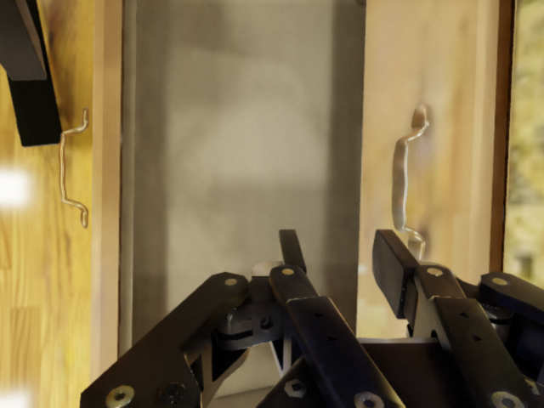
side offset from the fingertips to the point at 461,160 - right: 0.11 metres
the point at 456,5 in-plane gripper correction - right: 0.11 metres, up: 0.12 metres
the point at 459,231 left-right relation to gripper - right
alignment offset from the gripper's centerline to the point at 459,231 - right: 0.11 metres, down: 0.03 metres
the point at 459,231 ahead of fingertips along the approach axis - 0.09 metres
